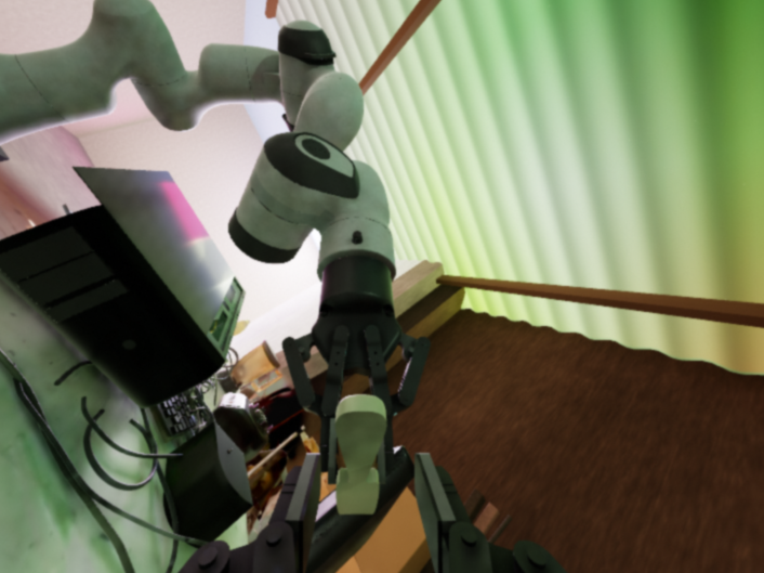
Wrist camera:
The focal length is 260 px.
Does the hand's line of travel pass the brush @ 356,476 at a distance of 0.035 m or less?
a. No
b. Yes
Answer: b
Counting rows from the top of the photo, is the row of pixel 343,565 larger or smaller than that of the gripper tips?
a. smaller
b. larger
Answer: b
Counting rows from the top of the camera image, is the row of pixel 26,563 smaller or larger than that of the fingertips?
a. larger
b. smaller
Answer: a
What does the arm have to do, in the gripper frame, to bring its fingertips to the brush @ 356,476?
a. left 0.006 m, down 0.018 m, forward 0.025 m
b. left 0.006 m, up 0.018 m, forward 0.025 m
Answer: a
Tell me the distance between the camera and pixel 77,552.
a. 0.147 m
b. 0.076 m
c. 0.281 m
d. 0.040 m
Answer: c
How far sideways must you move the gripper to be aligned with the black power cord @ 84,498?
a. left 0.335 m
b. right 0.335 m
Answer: a
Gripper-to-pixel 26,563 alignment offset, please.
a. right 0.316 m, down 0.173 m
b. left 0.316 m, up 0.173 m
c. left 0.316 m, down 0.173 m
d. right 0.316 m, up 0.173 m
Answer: c
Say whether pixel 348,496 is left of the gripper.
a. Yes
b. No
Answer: a
